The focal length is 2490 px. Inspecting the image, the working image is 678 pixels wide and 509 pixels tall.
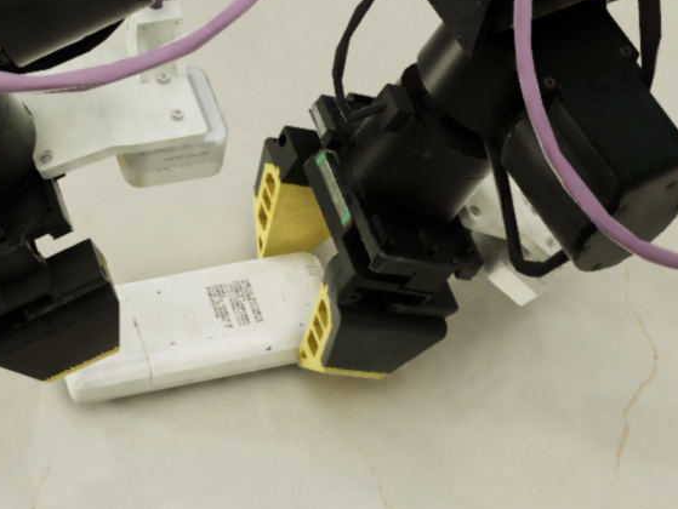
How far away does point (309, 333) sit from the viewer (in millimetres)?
1115

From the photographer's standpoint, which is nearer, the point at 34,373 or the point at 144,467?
the point at 34,373

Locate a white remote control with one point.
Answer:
(265, 319)

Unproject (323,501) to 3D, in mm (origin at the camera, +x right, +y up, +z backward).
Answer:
(-7, -110, -1103)

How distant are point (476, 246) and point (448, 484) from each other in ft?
0.359

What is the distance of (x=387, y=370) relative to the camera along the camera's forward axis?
111.9cm

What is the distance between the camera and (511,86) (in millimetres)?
1032

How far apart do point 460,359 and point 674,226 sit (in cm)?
14.3

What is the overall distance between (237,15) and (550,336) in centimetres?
36.4

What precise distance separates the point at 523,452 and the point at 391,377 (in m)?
0.071

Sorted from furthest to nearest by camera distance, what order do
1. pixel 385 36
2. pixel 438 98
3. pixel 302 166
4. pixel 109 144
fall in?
pixel 385 36
pixel 302 166
pixel 438 98
pixel 109 144

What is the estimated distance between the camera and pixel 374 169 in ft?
3.524

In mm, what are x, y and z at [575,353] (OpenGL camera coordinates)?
(111, -47, -1172)

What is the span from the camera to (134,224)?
46.67 inches

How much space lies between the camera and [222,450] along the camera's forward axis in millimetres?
1113

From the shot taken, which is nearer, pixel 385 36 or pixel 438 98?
pixel 438 98

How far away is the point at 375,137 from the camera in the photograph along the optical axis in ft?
3.521

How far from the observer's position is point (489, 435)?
1137mm
